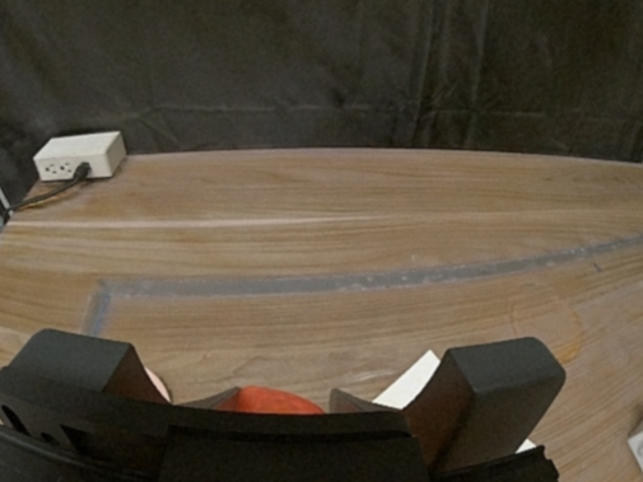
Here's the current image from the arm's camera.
* **the point at [82, 219]/the point at [553, 195] closer to camera:** point at [82, 219]
* **camera-to-white box located at [78, 149] distance (mm):** 418
* **which farther the point at [315, 172] or the point at [129, 224]:** point at [315, 172]
* **how much farther the point at [0, 101] is than the point at [381, 346] (mm):** 58
* **the point at [152, 449] depth (from camera) (mm):** 37
* **direct distance the point at [315, 172]–the white box located at [78, 149] (mm):** 359
* **the point at [129, 224]–the point at [0, 101] distance (mm):** 347
